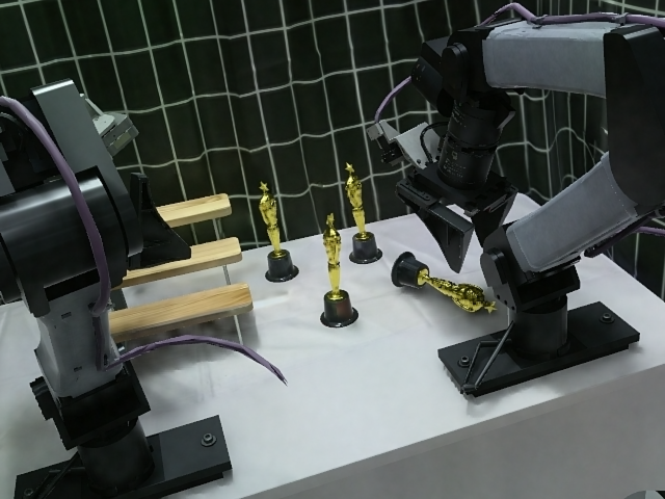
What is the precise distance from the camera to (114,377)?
2.169 ft

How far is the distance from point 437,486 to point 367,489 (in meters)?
0.077

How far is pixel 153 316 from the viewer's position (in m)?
0.898

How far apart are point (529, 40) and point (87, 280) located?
0.416 metres

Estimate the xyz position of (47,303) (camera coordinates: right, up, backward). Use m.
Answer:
(-0.185, -0.035, -0.478)

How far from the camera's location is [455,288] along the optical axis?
928 millimetres

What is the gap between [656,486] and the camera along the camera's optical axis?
0.840m

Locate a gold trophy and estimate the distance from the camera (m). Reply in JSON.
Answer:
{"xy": [418, 271], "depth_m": 0.954}

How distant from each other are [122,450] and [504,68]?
49.9 cm

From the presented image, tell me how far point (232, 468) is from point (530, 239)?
36.7 cm

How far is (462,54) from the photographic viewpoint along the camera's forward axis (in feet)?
2.317

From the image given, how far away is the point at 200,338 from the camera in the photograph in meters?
0.689

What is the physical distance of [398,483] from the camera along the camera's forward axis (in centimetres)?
73.4

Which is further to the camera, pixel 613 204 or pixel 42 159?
pixel 613 204

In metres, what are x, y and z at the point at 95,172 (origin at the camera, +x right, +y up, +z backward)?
(-0.154, 0.050, -0.477)

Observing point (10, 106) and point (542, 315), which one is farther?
point (542, 315)

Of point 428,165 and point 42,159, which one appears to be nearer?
point 42,159

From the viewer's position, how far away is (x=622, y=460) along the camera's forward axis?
2.661 ft
